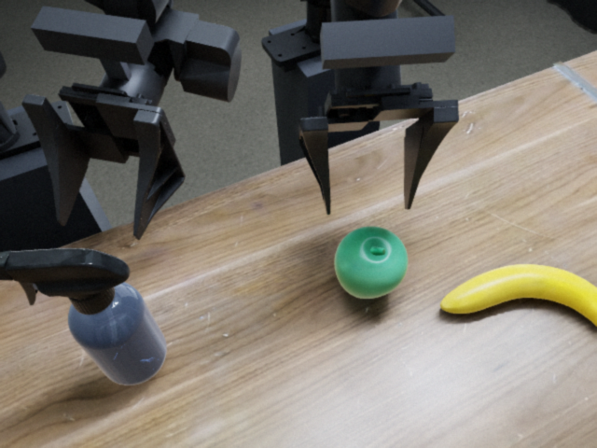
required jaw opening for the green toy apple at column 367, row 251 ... 6.8 cm
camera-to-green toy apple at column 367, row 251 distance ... 48.3 cm
